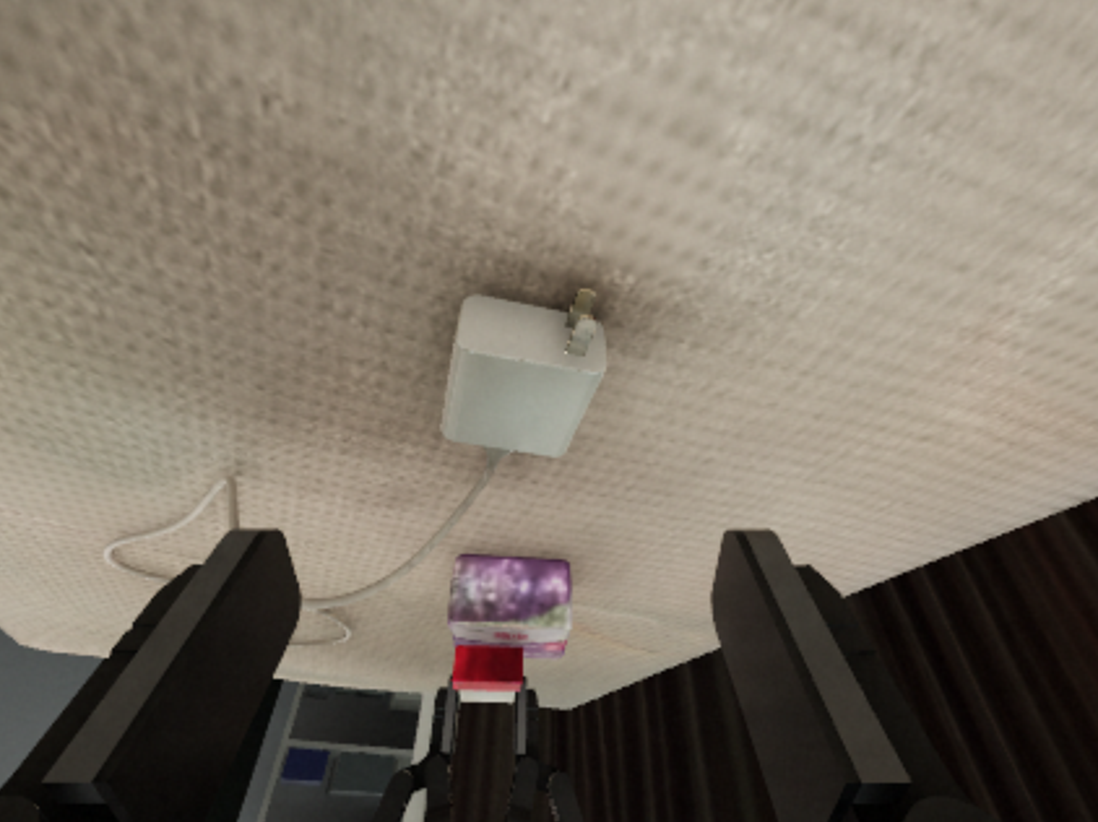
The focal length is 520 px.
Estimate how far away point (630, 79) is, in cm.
13.0
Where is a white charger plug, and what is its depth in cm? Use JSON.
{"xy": [521, 399], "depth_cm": 17.7}
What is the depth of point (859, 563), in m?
0.331
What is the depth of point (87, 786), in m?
0.053
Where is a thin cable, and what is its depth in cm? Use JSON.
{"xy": [446, 526], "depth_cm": 23.7}
